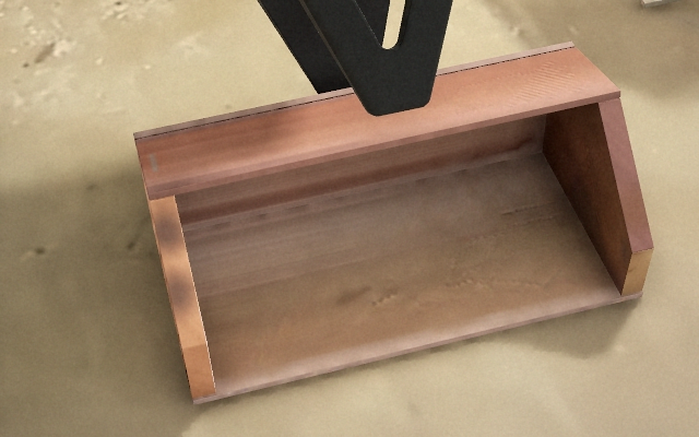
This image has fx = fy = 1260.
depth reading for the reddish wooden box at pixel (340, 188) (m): 0.36
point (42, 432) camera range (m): 0.32
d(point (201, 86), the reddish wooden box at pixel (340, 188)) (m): 0.07
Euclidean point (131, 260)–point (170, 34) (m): 0.10
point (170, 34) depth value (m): 0.43
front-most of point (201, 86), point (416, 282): point (416, 282)
